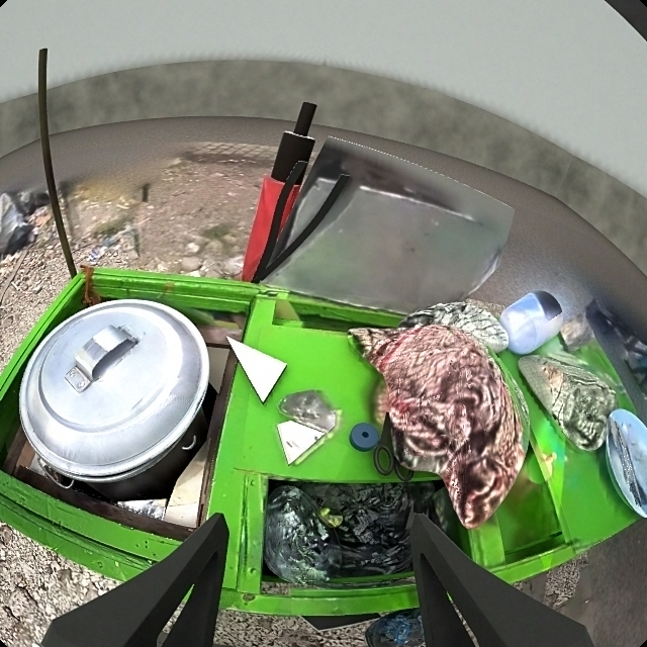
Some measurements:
distance from camera to point [23, 413] (centimetres)? Roughly is fine.
Answer:
approx. 24 cm
What's the depth of the grey flat fragment near [312, 412] in this frame (centimetres)? Roughly is fine.
Answer:
approx. 33 cm
Can you tell how far point [9, 395] is from the camera (centimetres)? Roughly is fine.
Answer:
approx. 26 cm
Can you see whether the grey-green cloth near [569, 402] or the silver pot lid near [113, 424] is farther from the camera?
Answer:
the grey-green cloth
depth of the crumpled red-white cloth near [450, 385]
Report lengths in centimetres. Roughly is fine.
Answer:
approx. 31 cm
How far into the scene is point [398, 421], counting from the camera (centimetres)? Roughly is fine.
Answer:
approx. 31 cm
Which is the more faraway one, point [540, 419] or point [246, 280]?
Answer:
point [246, 280]
How far from the crumpled red-white cloth near [450, 385] is the grey-green cloth near [569, 402] (centimetres)? Roughly is fine.
Answer:
approx. 25 cm
